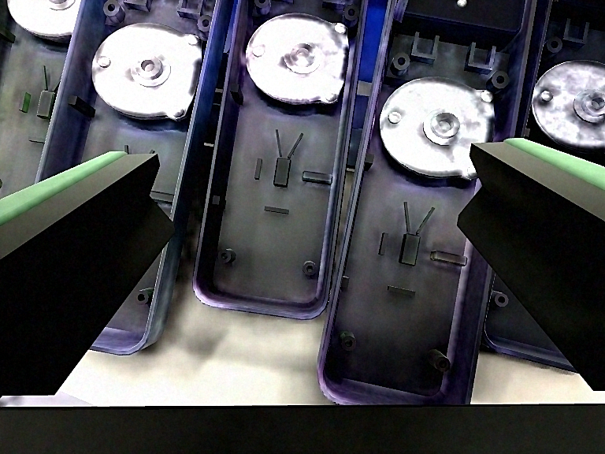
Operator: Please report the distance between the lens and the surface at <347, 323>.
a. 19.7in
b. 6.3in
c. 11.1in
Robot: b.
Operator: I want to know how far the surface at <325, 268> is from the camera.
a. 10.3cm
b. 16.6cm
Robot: b.
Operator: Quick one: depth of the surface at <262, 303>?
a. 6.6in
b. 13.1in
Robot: a.
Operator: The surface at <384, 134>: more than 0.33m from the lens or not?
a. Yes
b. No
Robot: b.
